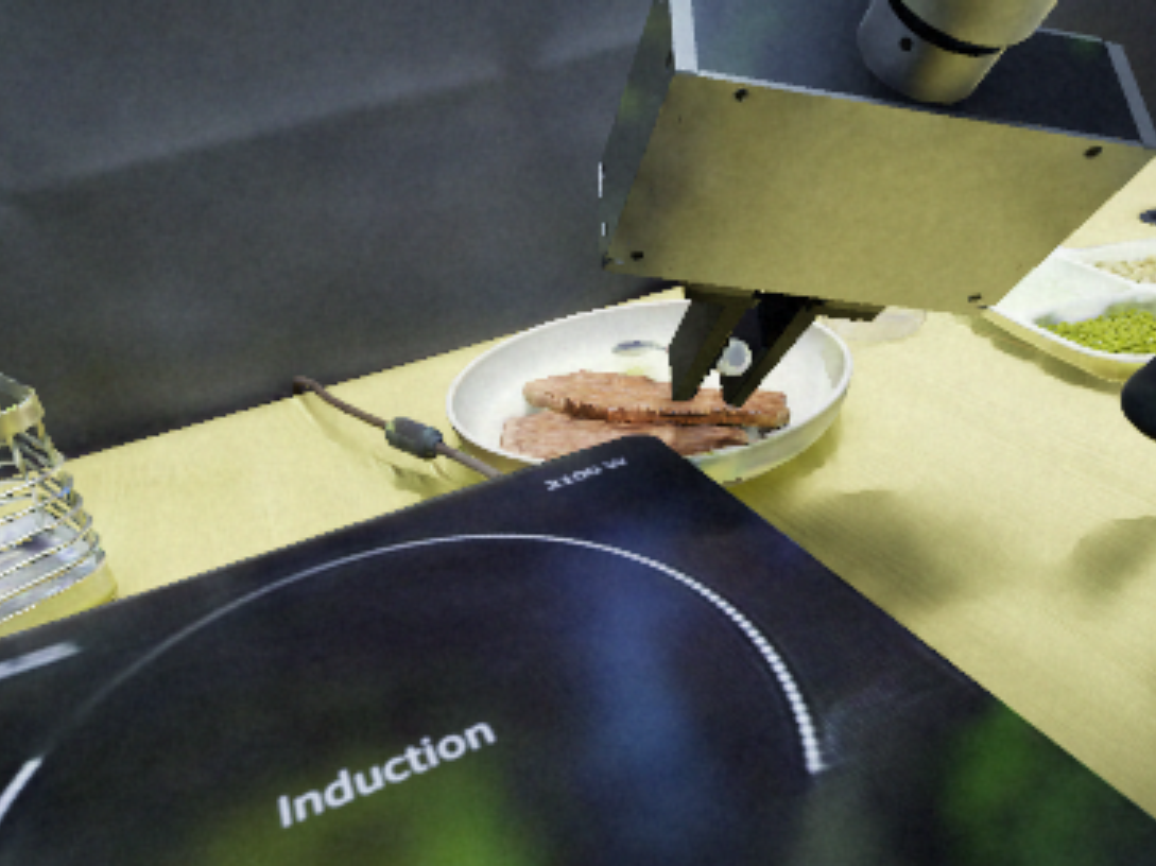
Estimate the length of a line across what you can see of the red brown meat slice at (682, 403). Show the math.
Real size ≈ 14.5 cm
Opposite edges: (522, 389), (790, 413)
Size in the image = √((790 − 522)² + (413 − 389)²) = 269 px
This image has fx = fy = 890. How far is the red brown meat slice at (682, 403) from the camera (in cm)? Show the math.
Distance from the camera = focal length × real size / size in the image = 890 × 14.5 / 269 = 48.0 cm
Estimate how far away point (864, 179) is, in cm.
26.0
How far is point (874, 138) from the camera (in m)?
0.24
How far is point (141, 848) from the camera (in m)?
0.22
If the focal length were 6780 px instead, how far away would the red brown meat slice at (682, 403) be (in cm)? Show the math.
Distance from the camera = focal length × real size / size in the image = 6780 × 14.5 / 269 = 365.5 cm
